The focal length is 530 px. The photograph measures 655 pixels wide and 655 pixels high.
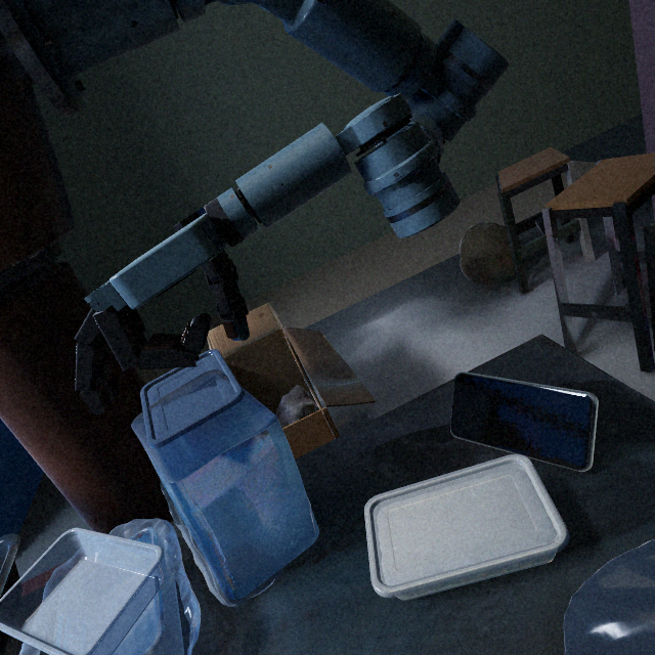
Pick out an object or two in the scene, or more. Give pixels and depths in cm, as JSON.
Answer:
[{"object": "blue plastic lid", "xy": [216, 402], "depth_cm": 53.2}, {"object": "stool", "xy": [592, 191], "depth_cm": 125.2}, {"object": "clear plastic container", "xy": [68, 586], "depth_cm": 50.1}]

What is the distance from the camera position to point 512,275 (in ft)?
6.63

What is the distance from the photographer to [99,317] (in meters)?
0.41

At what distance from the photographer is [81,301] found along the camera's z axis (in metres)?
0.60

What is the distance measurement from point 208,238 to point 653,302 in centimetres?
122.3

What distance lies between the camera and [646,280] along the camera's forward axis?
140.1 centimetres

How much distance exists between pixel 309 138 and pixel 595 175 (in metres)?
1.16

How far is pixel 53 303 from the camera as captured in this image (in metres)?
0.57

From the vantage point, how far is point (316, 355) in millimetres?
1387

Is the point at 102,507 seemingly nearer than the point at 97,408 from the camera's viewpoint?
No

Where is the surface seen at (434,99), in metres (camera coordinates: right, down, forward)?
(0.124, -0.264, 0.610)

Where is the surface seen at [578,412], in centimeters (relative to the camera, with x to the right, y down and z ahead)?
(22.1, 7.5, 46.3)

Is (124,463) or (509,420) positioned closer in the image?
(509,420)

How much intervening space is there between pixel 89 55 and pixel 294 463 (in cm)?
44.5

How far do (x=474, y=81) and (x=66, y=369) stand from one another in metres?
0.56

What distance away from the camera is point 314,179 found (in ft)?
1.41

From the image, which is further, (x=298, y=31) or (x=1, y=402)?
(x=1, y=402)

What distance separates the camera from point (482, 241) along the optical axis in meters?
1.95
